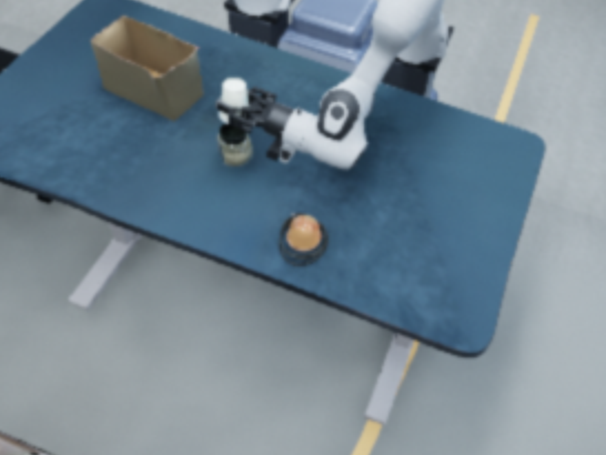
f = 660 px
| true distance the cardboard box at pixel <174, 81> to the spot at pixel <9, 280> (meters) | 1.1 |
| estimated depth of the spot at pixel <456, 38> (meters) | 3.2 |
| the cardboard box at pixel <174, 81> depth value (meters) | 1.7 |
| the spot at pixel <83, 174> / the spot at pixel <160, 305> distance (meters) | 0.8 |
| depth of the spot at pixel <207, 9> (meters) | 3.2 |
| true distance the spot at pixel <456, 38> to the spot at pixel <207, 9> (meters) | 1.2 |
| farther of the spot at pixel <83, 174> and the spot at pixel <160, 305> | spot at pixel <160, 305> |
